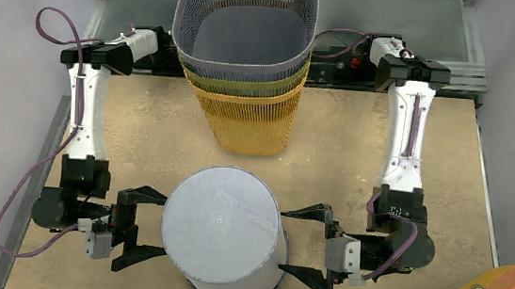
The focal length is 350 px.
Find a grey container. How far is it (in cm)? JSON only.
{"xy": [265, 43], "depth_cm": 83.7}
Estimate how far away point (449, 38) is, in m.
1.008
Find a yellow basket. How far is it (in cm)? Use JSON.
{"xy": [237, 132], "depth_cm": 80.2}
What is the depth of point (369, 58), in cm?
86.6
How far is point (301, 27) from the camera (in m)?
0.737
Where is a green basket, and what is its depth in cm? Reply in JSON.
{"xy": [298, 77], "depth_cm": 62.1}
